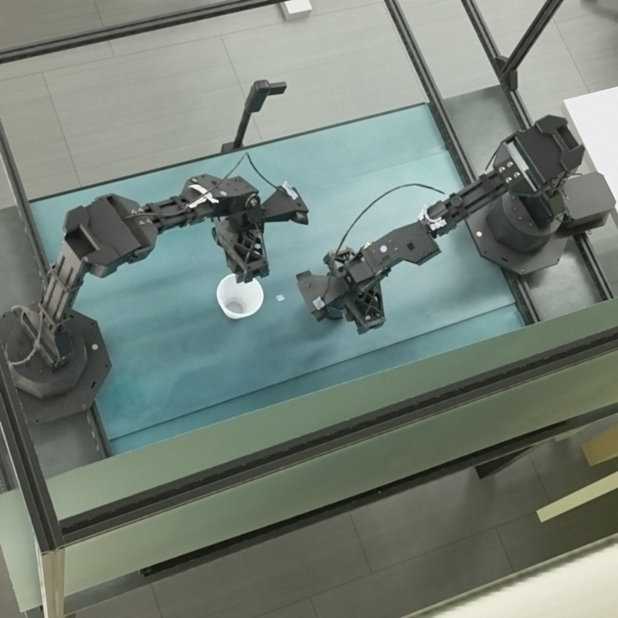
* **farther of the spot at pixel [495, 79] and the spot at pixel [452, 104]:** spot at pixel [495, 79]
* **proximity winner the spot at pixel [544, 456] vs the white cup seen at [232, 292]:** white cup seen at [232, 292]
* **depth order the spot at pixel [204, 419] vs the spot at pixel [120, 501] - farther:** spot at pixel [204, 419]
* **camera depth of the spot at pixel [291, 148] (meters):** 2.21
